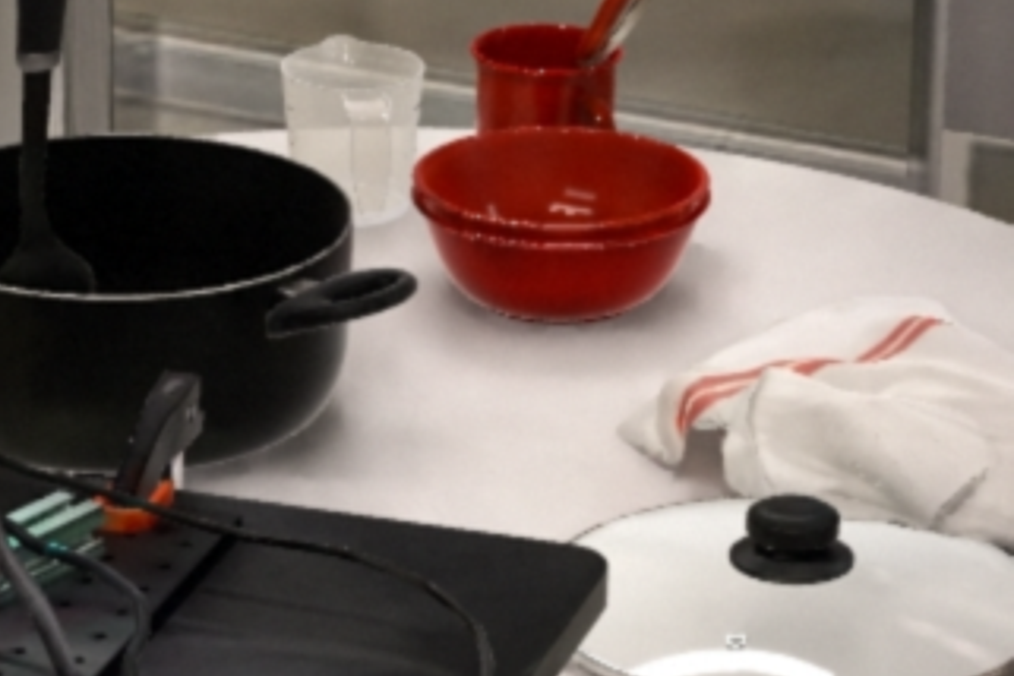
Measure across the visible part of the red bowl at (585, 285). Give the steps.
True size ≈ 13.3 cm
Edges: (436, 255), (682, 255)
Apparent size = 682 − 436 = 246 px
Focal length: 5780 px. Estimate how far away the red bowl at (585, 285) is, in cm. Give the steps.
Depth = focal length × true size ÷ apparent size = 5780 × 13.3 ÷ 246 = 312.5 cm
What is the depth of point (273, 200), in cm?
309.1
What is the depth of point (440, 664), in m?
2.360
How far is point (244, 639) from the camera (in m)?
2.384
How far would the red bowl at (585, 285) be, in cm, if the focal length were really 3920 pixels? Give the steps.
Depth = focal length × true size ÷ apparent size = 3920 × 13.3 ÷ 246 = 211.9 cm
